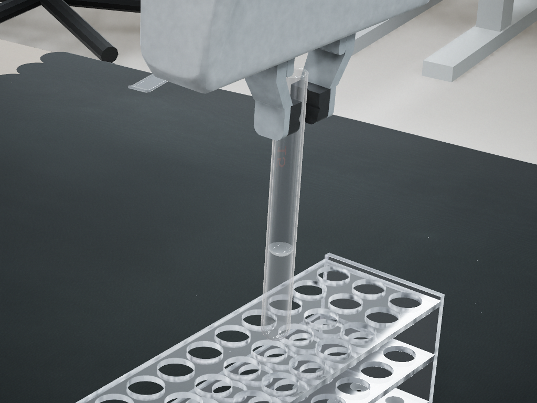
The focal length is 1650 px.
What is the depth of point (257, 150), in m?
1.317
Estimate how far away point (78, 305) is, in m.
1.064
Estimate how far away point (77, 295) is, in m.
1.077
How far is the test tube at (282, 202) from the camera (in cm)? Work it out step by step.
Real span: about 1.5 cm
Edge pixels: (268, 202), (298, 204)
Span in the image = sqrt((298 - 268)^2 + (204 - 202)^2) = 30 px
Depth = focal length * real span / span in the image = 1650 * 1.5 / 30 = 82.5 cm
